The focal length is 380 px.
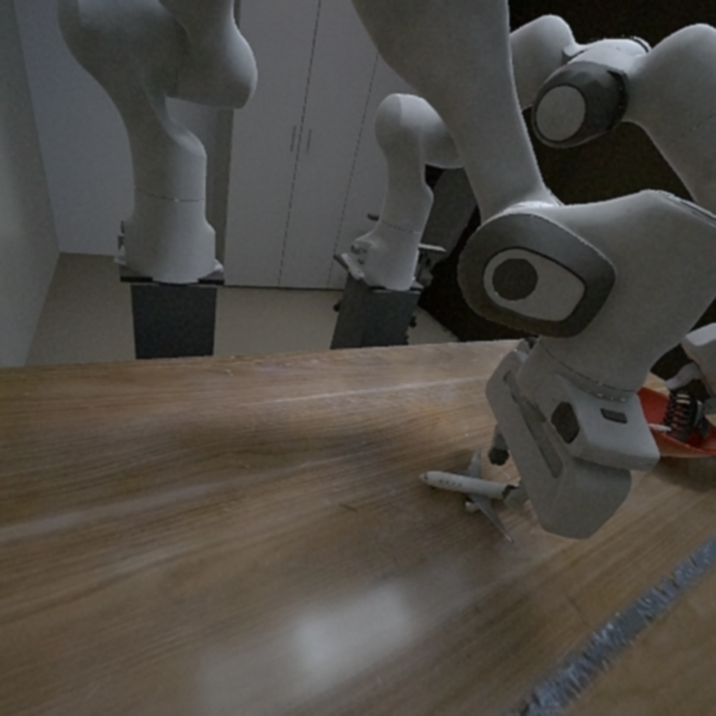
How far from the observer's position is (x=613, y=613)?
0.350 meters

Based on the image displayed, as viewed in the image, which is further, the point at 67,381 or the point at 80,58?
the point at 80,58

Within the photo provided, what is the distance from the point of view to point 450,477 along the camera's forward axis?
0.412 m

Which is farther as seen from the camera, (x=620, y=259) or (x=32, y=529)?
(x=32, y=529)

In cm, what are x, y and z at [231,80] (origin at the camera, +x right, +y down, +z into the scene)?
(-18.9, -41.5, 56.5)

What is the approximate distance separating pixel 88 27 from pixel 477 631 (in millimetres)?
779

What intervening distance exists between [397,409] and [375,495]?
0.519 ft

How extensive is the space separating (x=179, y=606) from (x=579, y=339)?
1.176 ft

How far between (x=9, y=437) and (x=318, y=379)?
331 mm

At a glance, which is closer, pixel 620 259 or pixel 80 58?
pixel 620 259

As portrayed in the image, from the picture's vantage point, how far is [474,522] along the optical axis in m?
0.399

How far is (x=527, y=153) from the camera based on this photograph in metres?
0.355

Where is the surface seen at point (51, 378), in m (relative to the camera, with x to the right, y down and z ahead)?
(-0.343, 0.023, 0.421)

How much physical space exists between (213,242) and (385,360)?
1.308ft

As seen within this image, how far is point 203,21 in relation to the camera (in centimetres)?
46.2

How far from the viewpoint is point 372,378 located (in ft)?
1.907

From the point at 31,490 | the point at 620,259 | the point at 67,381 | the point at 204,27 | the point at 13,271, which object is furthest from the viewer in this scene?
the point at 13,271

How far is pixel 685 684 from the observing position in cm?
31.3

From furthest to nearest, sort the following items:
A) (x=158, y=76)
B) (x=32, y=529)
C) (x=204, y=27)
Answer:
(x=158, y=76), (x=204, y=27), (x=32, y=529)

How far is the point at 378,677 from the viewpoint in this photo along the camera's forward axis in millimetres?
265

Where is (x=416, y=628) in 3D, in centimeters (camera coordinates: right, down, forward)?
(4.6, 21.3, 29.8)

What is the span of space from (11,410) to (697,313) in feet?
1.953

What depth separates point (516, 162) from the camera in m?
0.359
